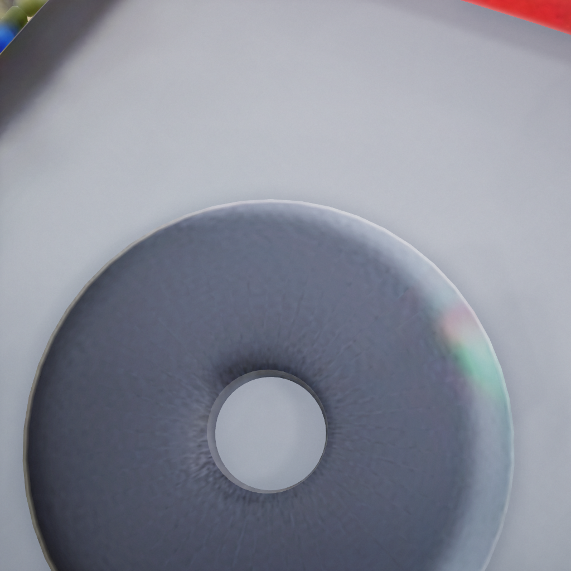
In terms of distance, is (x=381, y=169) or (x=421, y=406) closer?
(x=421, y=406)

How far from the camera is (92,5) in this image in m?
0.118

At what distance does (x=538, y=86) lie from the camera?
0.112 m

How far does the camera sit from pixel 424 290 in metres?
0.091

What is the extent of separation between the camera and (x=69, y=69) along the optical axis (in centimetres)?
11.5

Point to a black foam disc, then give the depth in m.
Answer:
[402, 506], 0.084 m

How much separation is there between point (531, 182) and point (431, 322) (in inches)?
1.36

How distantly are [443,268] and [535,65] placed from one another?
0.039 metres

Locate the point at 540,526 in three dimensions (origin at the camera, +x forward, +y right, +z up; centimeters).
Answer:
(9.6, 3.6, -3.4)

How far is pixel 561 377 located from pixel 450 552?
0.033 meters

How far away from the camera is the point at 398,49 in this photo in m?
0.115

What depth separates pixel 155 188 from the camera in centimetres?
11.0

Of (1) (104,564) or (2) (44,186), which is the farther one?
(2) (44,186)

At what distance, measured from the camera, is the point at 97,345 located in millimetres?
90

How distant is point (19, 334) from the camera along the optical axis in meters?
0.104

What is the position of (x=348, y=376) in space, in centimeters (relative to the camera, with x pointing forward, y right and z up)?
(8.8, 0.8, -1.2)
